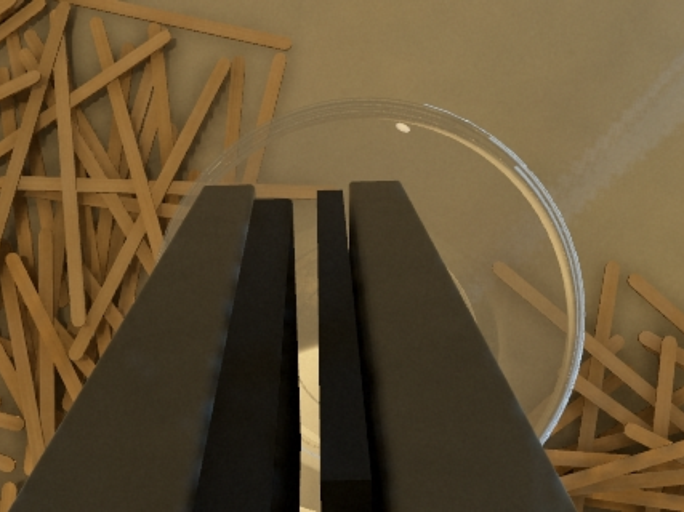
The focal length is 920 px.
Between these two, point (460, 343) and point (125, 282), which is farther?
point (125, 282)

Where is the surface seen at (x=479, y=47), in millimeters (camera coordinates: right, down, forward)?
(57, -87, 386)

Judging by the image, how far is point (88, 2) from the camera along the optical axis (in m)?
0.392

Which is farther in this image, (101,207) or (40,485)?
(101,207)

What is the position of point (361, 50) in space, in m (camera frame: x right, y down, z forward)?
(0.008, -0.086, 0.387)

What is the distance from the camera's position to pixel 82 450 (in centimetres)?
3.8

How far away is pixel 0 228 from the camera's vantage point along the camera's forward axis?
0.363m

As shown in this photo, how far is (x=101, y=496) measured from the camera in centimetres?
3.5

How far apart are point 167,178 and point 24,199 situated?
2.43 inches

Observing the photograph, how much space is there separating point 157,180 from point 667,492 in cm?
23.2

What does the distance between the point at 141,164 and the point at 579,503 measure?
0.216 meters

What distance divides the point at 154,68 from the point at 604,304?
0.207m

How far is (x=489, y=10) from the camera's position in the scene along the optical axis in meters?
0.389

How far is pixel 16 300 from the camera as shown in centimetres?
36.6

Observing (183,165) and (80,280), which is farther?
(183,165)

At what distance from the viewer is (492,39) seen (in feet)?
1.268

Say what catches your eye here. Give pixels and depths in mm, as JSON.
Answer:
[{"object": "wooden stick", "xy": [50, 330], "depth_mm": 362}]

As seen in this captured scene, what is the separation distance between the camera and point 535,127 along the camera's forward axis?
1.247ft
